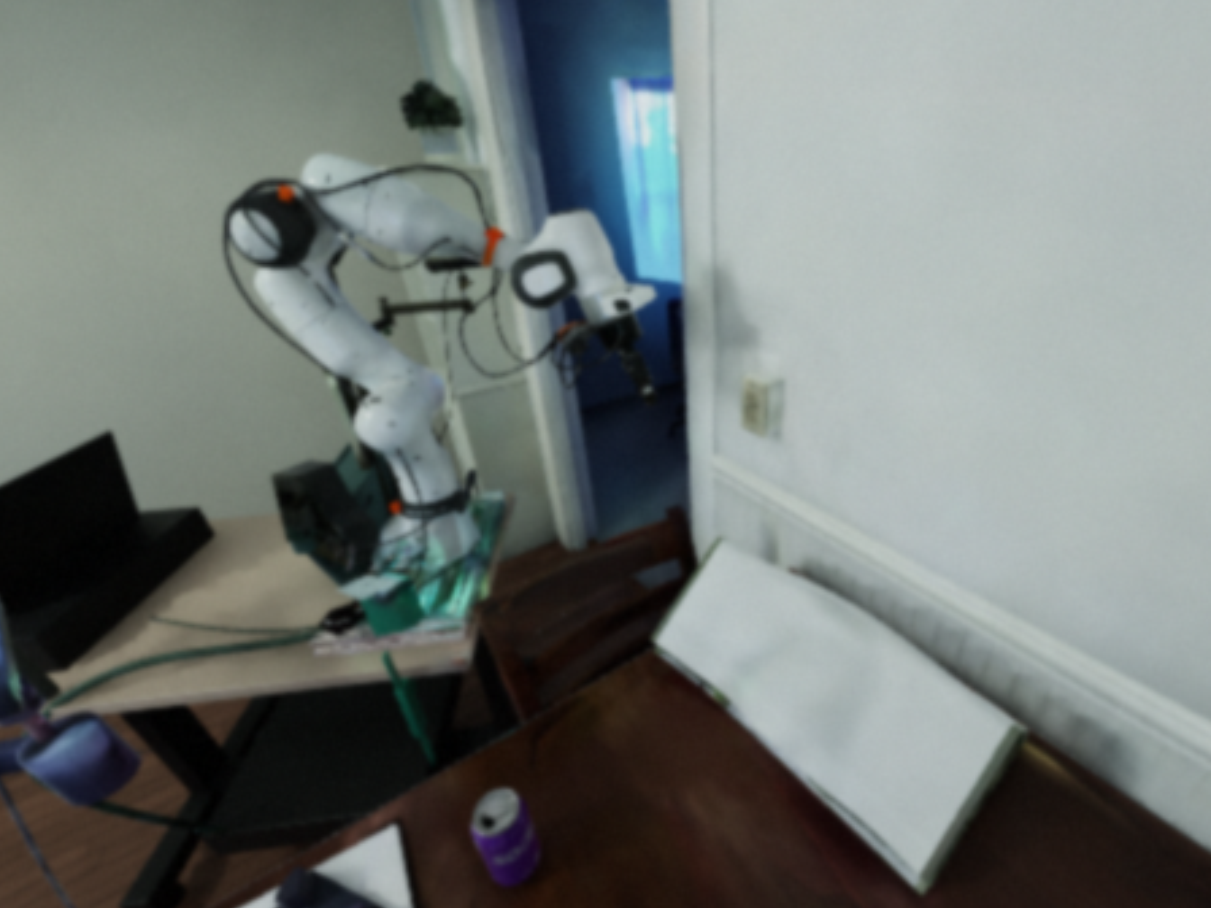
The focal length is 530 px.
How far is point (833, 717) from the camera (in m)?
0.737
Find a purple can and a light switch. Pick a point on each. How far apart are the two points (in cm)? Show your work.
Purple can: at (509, 847), depth ≈ 62.5 cm
Light switch: at (758, 417), depth ≈ 105.5 cm
Gap across the image ≈ 67.2 cm
Depth gap = 105.5 - 62.5 = 43.0 cm
Total distance = sqrt(gap across the image^2 + depth gap^2) = sqrt(67.2^2 + 43.0^2) = 79.8 cm
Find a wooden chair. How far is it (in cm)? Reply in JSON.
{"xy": [641, 544], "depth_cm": 102.7}
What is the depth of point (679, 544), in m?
1.059
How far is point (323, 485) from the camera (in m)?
1.028
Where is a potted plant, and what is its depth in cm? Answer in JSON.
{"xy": [431, 104], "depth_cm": 166.4}
